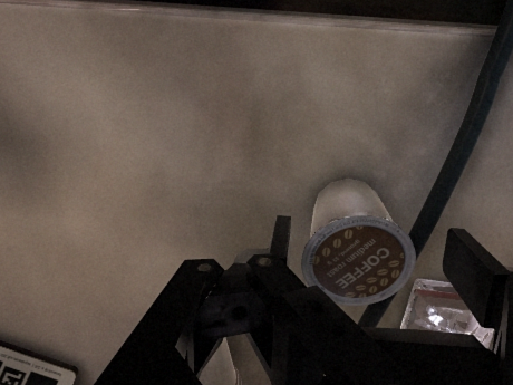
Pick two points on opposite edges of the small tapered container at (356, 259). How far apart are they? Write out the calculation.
Physical size ≈ 5.3 cm
Endpoints: (315, 204), (386, 298)
Size in pixels = √((386 - 315)² + (298 - 204)²) = 118 px
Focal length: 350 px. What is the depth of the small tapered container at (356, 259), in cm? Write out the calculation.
Distance = focal length · physical size / size in pixels = 350 · 5.3 / 118 = 15.7 cm
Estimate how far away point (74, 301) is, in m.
0.236
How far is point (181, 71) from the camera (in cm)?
16.8
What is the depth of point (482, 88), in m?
0.149
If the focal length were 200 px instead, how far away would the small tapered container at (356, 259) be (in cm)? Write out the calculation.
Distance = focal length · physical size / size in pixels = 200 · 5.3 / 118 = 9.0 cm
